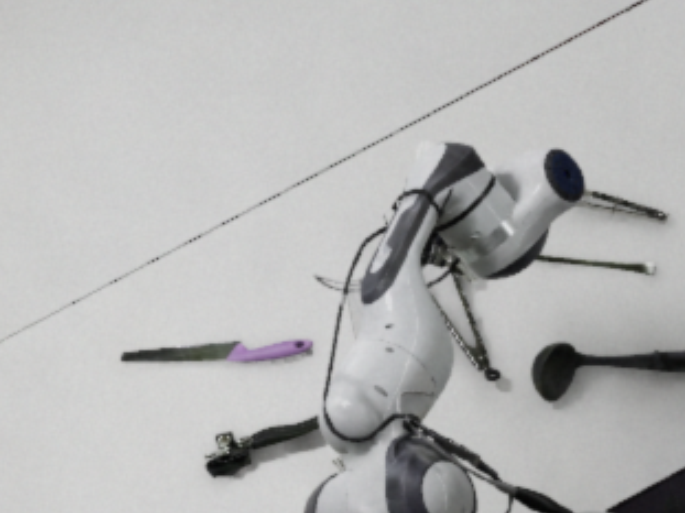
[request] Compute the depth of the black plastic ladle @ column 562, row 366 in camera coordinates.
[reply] It's 2.30 m away.
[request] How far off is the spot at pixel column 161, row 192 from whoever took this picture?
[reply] 2.62 m.
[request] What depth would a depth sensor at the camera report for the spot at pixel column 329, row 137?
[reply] Looks like 2.60 m.
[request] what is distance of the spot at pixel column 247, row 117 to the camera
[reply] Maybe 2.66 m.
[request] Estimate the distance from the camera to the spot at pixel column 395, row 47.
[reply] The camera is 2.67 m from the spot at pixel column 395, row 47.
